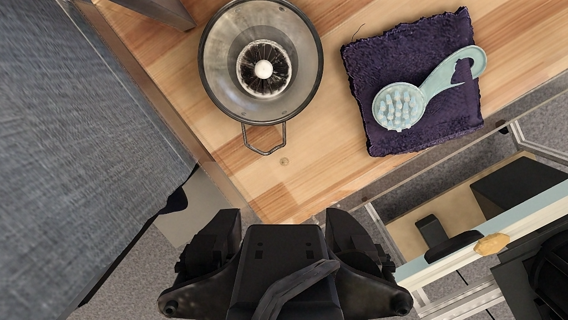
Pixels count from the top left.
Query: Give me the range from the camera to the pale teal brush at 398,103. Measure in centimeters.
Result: Roughly 24.0 centimeters
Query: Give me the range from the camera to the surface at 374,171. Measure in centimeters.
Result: Roughly 29.5 centimeters
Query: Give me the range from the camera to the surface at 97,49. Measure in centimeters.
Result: Roughly 25.8 centimeters
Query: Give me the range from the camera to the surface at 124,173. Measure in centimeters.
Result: Roughly 20.2 centimeters
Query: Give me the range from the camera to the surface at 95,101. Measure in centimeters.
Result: Roughly 21.6 centimeters
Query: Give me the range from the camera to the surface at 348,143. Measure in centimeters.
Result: Roughly 28.6 centimeters
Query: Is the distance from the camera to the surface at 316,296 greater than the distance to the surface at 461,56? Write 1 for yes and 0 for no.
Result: 0
